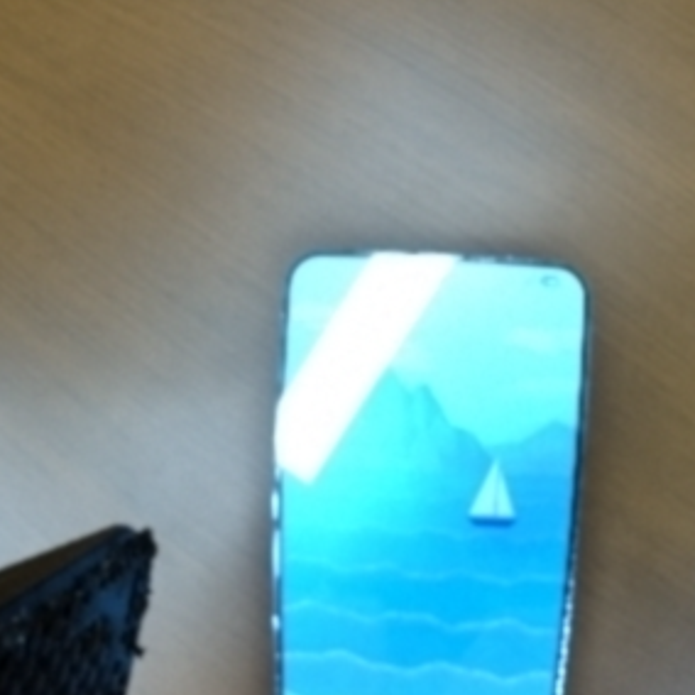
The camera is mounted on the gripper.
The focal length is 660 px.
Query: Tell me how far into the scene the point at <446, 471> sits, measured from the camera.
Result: 14.6 cm
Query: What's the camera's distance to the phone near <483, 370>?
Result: 14.5 cm
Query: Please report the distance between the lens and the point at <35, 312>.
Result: 17.0 cm
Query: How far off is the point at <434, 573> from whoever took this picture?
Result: 14.5 cm
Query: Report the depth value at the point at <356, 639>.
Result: 14.8 cm
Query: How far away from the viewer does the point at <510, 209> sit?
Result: 15.6 cm
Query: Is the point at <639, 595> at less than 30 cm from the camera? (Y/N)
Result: Y
